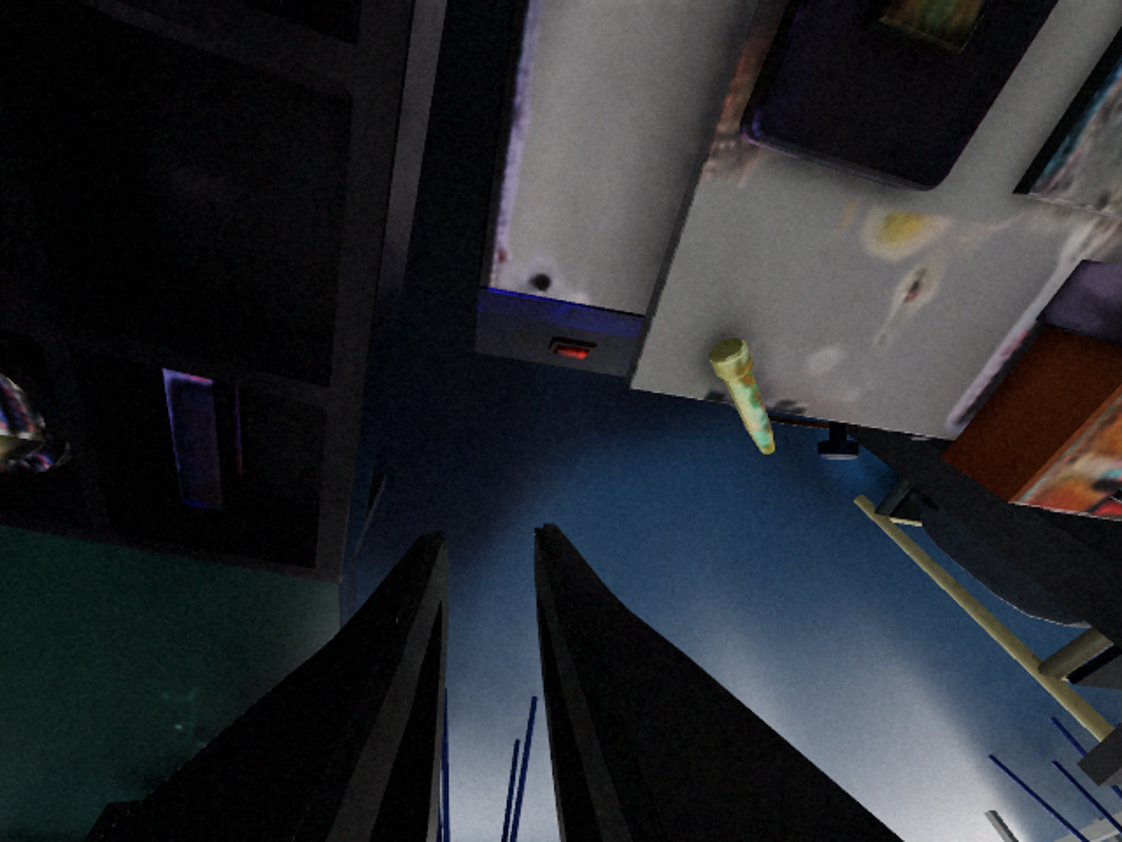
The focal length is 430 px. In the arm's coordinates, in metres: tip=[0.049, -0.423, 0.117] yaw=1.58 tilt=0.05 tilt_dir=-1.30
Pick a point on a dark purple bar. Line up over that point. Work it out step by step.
Dark purple bar: pixel (197, 400)
Spot straight below the gripper: (504, 329)
Offset right in the image: about -0.086 m
Offset up in the image: about 0.018 m, ignoring height (the point only appears below the landing spot because of the viewpoint)
Image right, in the arm's axes = (cos(yaw), sin(yaw)) = (cos(1.58), sin(1.58)) = (-0.009, 1.000)
Image up, in the arm's axes = (-sin(yaw), cos(yaw)) = (-1.000, -0.009)
Move = offset right * image right + offset up * image up = -0.086 * (-0.009, 1.000) + 0.018 * (-1.000, -0.009) = (-0.017, -0.086) m
New position = tip + move = (0.049, -0.423) + (-0.017, -0.086) = (0.032, -0.509) m
Length of the move = sqrt((-0.017)^2 + (-0.086)^2) = 0.088 m
Lined up before moving (within 0.02 m)? 0.088 >= 0.02, so no
